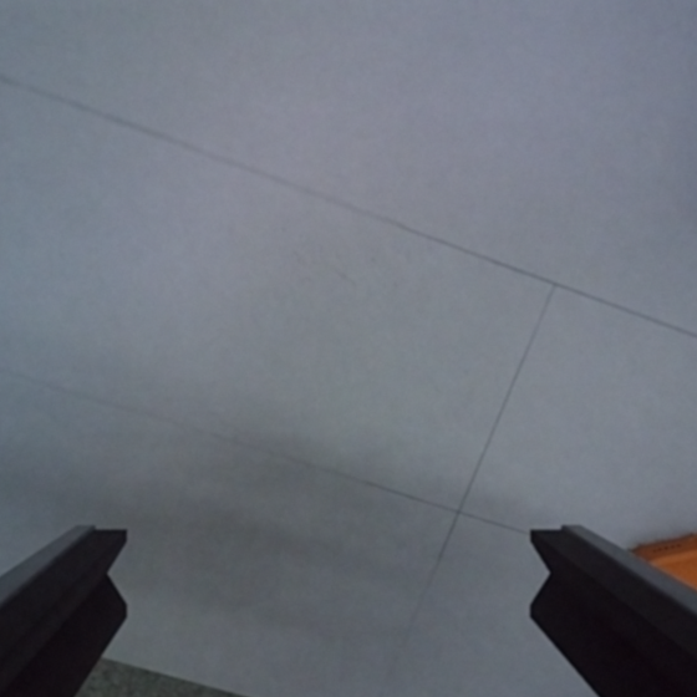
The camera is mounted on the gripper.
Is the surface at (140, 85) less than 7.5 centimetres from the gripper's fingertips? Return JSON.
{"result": false}
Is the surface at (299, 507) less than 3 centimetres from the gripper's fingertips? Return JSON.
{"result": false}
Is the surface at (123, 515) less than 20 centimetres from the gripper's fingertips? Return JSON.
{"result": true}
